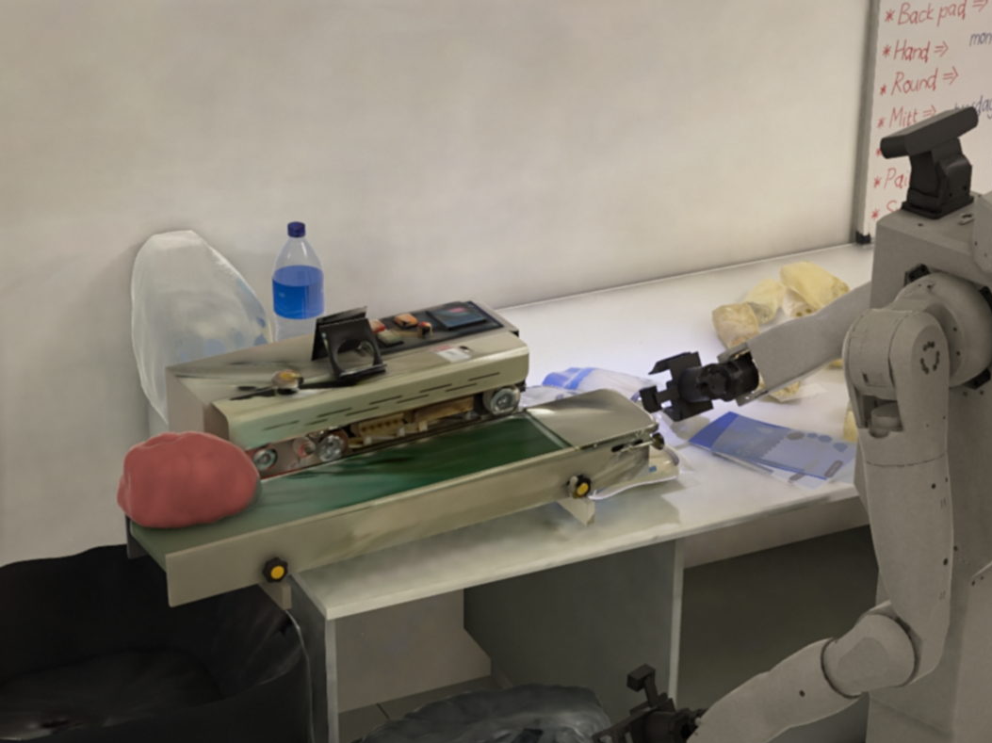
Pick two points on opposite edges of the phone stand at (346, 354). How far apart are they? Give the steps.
Actual size: about 11.0 cm
Opposite edges: (336, 313), (353, 379)
Apparent size = sqrt((353 - 336)^2 + (379 - 313)^2) = 68 px
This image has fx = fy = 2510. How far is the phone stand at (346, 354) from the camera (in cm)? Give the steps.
Depth = focal length * actual size / apparent size = 2510 * 11.0 / 68 = 406.0 cm
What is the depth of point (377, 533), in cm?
376.4
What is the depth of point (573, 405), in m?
4.024
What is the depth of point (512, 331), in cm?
399.0
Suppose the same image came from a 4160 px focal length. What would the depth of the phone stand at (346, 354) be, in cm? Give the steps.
Depth = focal length * actual size / apparent size = 4160 * 11.0 / 68 = 672.9 cm
